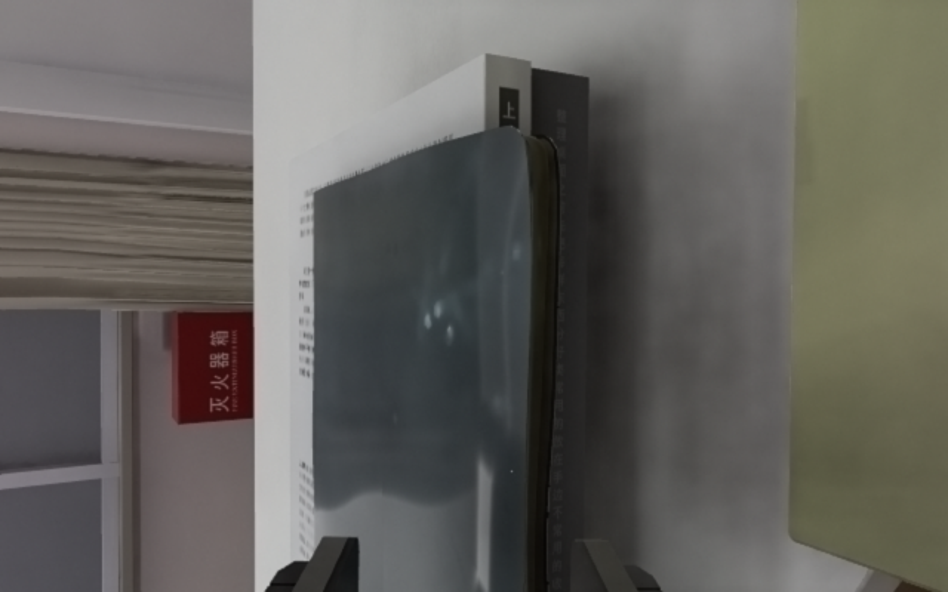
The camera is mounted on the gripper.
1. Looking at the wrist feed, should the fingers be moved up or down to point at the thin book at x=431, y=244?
up
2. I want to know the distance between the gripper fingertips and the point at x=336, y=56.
37.5 cm
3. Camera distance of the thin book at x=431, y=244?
18.3 cm
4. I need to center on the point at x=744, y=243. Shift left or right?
right
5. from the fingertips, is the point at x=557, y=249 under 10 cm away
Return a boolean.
true
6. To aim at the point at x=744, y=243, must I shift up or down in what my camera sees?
up
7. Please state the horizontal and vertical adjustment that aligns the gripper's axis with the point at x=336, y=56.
left: 7.7 cm; up: 19.4 cm
